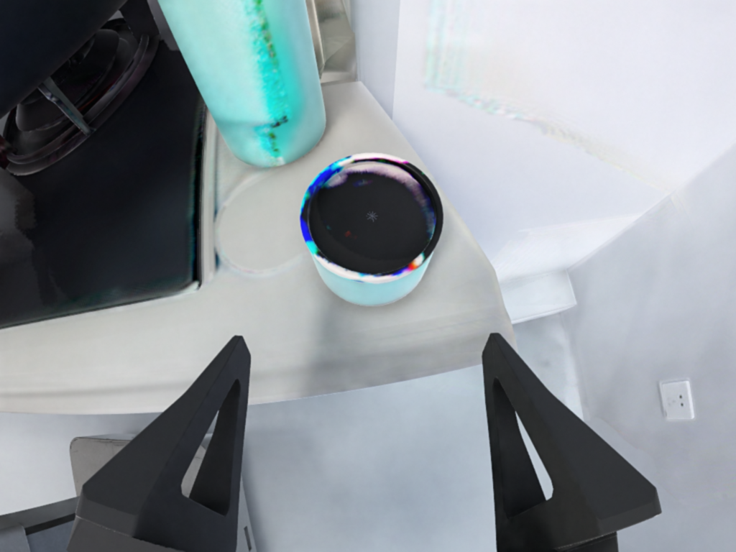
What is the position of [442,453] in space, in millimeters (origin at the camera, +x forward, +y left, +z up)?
(978, -218, -520)

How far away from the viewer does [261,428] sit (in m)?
1.002

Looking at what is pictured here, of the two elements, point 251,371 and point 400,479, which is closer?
point 251,371

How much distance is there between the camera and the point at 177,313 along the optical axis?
195 millimetres

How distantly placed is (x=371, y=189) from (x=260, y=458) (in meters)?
1.050

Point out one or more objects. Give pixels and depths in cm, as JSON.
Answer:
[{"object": "pot support", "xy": [133, 16], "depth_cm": 23.1}, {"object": "teal cup", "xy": [399, 221], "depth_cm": 16.0}]

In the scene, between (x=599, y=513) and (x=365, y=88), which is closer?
(x=599, y=513)

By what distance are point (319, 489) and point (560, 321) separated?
3.021ft

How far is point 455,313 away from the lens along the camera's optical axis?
0.194 m

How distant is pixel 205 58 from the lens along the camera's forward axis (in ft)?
0.440

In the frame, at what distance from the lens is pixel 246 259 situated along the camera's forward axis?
20.4cm

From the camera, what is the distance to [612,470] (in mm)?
61

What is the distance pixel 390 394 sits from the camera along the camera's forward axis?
103.2 centimetres

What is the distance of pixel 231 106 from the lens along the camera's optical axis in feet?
0.544

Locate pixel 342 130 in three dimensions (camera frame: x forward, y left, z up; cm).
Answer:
(23.0, 1.7, 9.7)

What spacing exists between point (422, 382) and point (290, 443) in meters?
0.432

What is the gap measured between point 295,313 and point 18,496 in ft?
6.145

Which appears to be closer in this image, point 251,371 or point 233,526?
point 233,526
